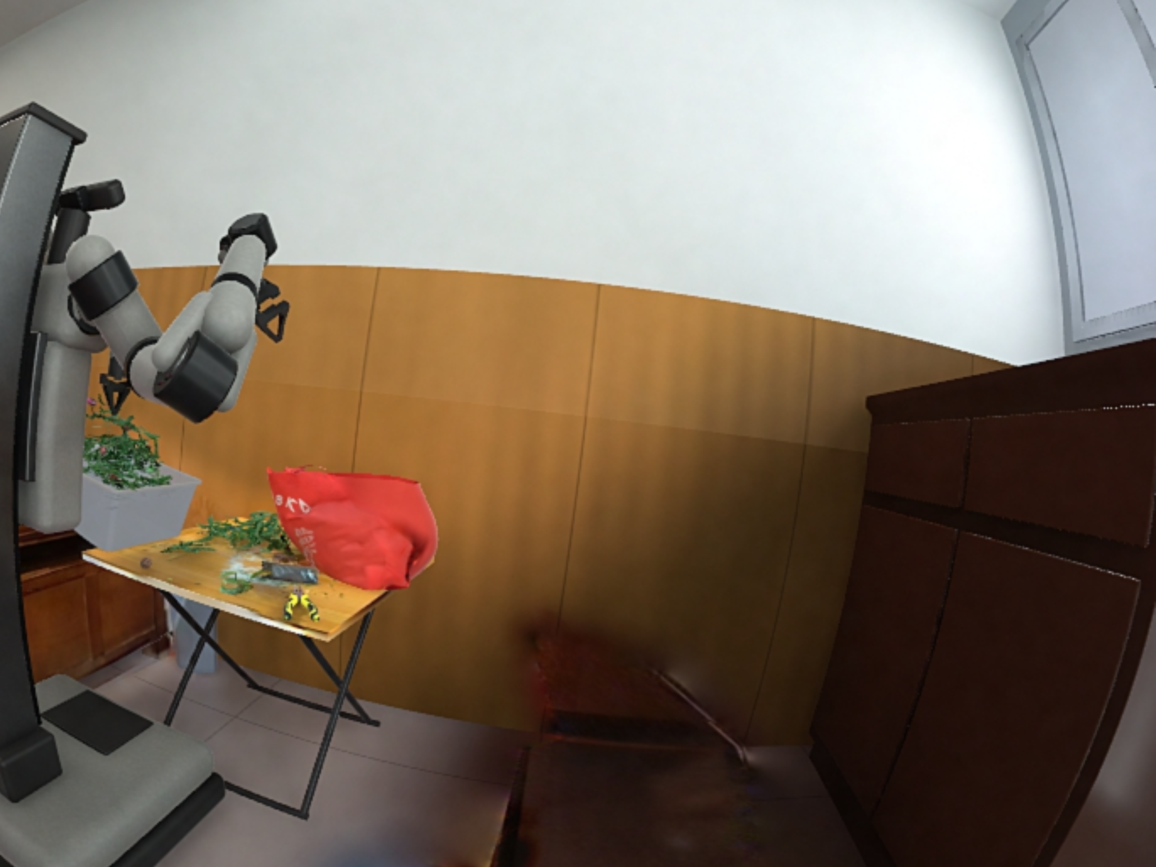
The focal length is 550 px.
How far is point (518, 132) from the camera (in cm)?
140.8
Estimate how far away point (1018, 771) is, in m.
0.438
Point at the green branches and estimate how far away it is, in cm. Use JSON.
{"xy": [112, 465], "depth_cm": 93.5}
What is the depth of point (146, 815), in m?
0.607
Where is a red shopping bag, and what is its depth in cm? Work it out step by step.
Position in the image: (352, 512)
Endpoints: (279, 519), (437, 540)
Apparent size = sqrt((437 - 279)**2 + (540 - 519)**2) = 159 px
Actual size ~ 34.7 cm
Depth = focal length * actual size / apparent size = 550 * 34.7 / 159 = 120.0 cm
